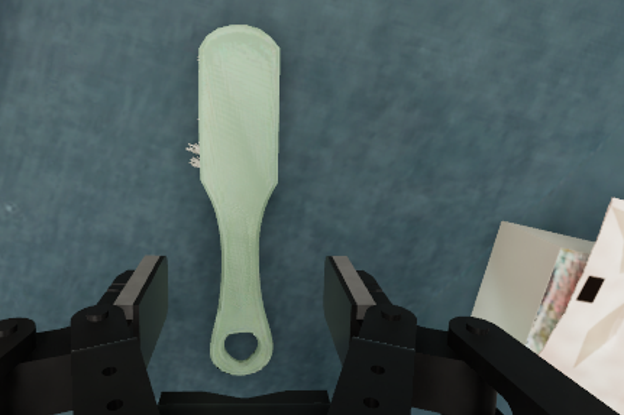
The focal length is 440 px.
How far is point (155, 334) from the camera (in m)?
0.133
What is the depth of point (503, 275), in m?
0.207
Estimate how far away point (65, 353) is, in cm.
9.8
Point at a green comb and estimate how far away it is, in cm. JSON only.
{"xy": [254, 87], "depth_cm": 18.3}
